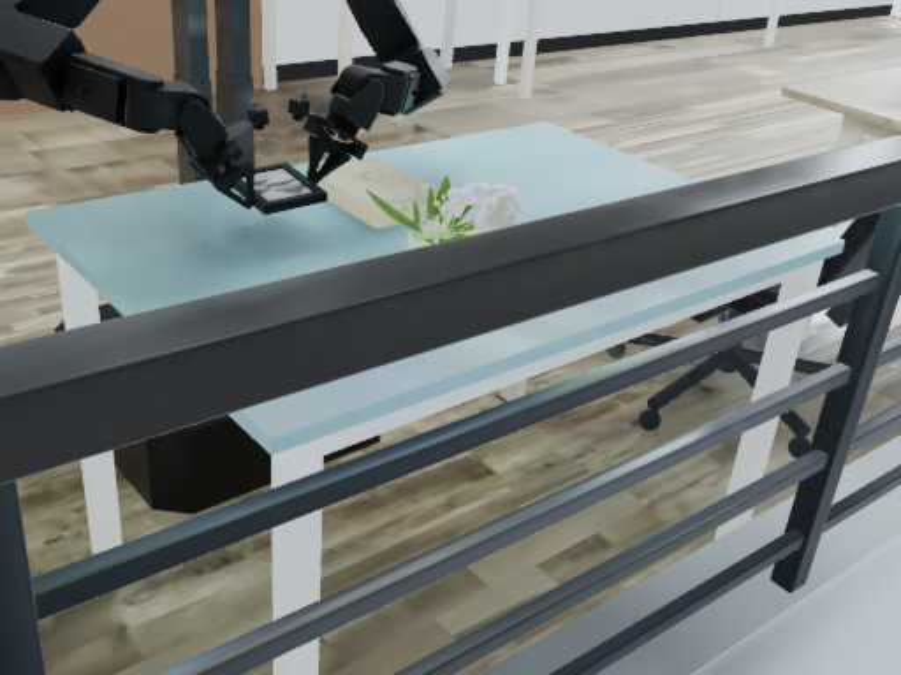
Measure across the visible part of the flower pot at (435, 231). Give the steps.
Actual span ~ 19.0 cm
Edge pixels: (392, 218), (515, 189)
Span in the image = sqrt((515 - 392)**2 + (218 - 189)**2) = 126 px
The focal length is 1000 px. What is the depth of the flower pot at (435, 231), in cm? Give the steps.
Depth = focal length * actual span / span in the image = 1000 * 19.0 / 126 = 150.8 cm
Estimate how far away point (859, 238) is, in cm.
213.4
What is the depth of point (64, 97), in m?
1.478
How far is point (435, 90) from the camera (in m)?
1.815
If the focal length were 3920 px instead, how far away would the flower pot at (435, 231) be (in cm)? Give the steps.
Depth = focal length * actual span / span in the image = 3920 * 19.0 / 126 = 591.1 cm
